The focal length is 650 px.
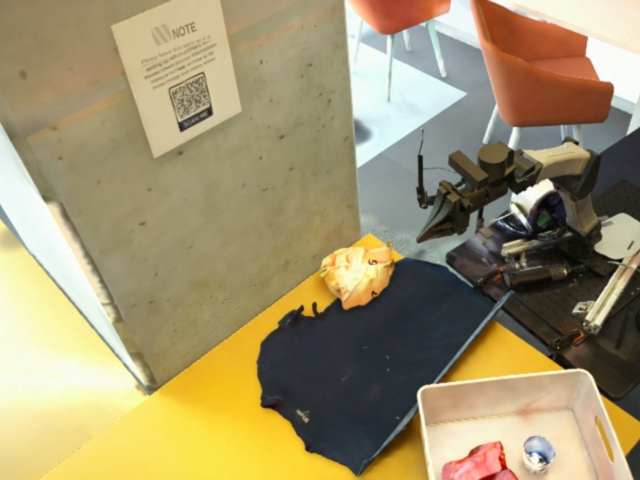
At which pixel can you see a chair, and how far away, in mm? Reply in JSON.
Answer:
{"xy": [511, 43], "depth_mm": 2915}

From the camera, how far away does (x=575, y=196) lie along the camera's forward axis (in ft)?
4.87

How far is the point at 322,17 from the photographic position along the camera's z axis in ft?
4.60

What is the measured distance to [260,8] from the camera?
4.191 feet

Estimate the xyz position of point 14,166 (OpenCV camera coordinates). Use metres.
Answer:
(-0.576, -0.139, 1.239)

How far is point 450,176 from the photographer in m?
3.19

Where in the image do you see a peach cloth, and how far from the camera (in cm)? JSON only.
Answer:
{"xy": [364, 272], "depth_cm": 172.5}

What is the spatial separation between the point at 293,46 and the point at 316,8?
93 mm

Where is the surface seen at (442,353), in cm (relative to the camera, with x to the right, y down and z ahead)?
(31.3, 29.0, 164.8)

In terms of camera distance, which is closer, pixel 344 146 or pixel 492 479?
pixel 492 479

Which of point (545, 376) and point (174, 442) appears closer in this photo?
point (545, 376)

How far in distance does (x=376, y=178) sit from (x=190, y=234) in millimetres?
1886

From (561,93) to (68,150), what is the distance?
2096 millimetres

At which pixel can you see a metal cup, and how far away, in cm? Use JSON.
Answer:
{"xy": [535, 451], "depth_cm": 143.0}

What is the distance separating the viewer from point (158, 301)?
1504 millimetres

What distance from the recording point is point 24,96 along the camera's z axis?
105.1cm

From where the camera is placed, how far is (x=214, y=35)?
48.53 inches

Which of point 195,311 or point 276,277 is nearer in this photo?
point 195,311

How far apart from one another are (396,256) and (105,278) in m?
0.86

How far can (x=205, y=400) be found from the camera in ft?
5.34
